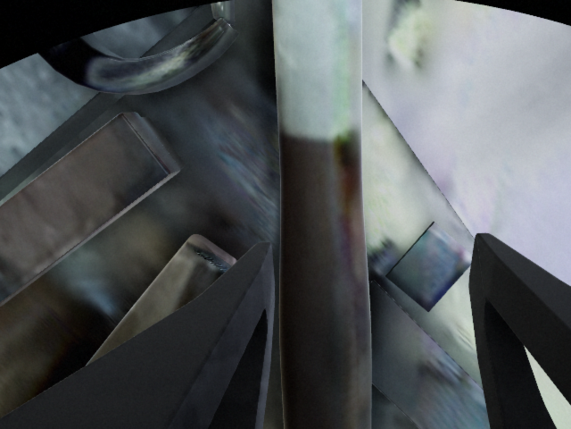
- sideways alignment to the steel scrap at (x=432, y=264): right 1 inch
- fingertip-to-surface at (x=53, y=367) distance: 6 inches
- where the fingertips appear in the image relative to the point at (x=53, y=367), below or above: above
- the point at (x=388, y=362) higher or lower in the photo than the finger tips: lower
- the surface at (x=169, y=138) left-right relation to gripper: left
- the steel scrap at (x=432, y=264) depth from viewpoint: 8 inches
